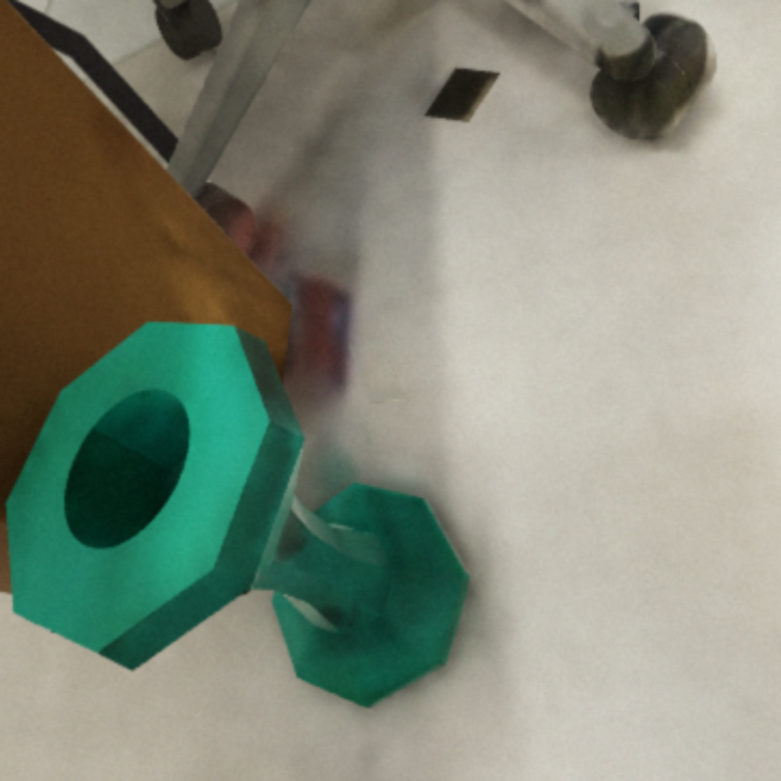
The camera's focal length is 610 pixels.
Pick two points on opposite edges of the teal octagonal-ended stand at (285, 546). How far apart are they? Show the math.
True size ≈ 23.4 cm
Endpoints: (41, 430), (456, 628)
Apparent size = √((456 − 41)² + (628 − 430)²) = 460 px
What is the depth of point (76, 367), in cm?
31.8
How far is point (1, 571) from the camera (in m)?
0.378
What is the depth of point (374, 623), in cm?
35.4
